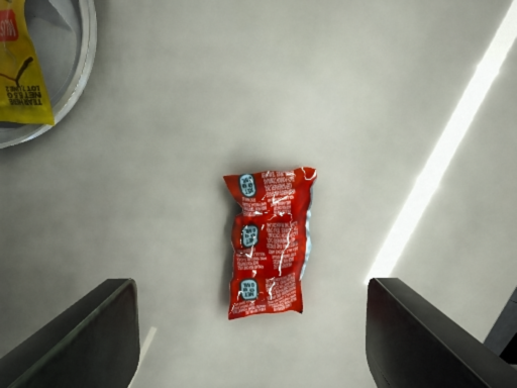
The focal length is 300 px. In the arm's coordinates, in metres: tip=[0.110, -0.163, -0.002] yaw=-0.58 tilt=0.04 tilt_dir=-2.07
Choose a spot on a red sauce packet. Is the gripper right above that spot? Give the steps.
Red sauce packet: at (271, 269)
Spot straight below the gripper: (256, 246)
Gap right in the picture ≈ 0.006 m
Gap up in the picture ≈ -0.009 m
Picture right, in the arm's axes = (cos(yaw), sin(yaw)) = (cos(-0.58), sin(-0.58)) = (0.836, -0.548)
Picture up, in the arm's axes = (-sin(yaw), cos(yaw)) = (0.548, 0.836)
Move = gap right × picture right + gap up × picture up = 0.006 × (0.836, -0.548) + (-0.009) × (0.548, 0.836) = (0.000, -0.011) m
Goal = tip + move = (0.110, -0.163) + (0.000, -0.011) = (0.110, -0.174) m
Distance to move = √(0.000² + (-0.011)²) = 0.011 m
Lined up (within 0.02 m)? 0.011 < 0.02, so yes
